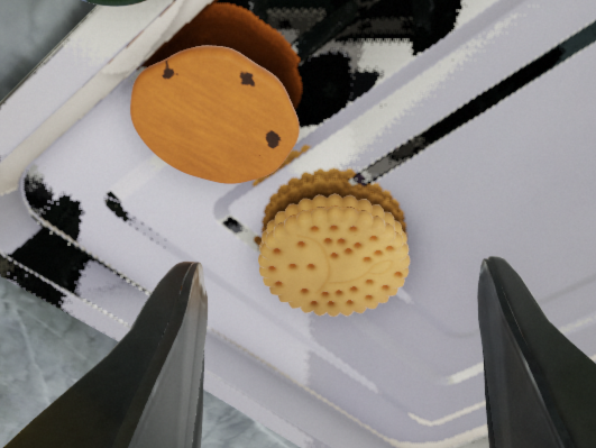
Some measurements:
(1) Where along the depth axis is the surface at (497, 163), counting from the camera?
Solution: 20.7 cm
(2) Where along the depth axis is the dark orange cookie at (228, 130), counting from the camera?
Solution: 18.9 cm
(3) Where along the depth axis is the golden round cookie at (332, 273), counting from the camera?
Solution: 22.7 cm
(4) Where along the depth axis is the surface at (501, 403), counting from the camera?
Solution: 13.8 cm
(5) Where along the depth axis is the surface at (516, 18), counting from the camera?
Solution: 17.7 cm
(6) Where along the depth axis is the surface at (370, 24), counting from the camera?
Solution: 17.9 cm
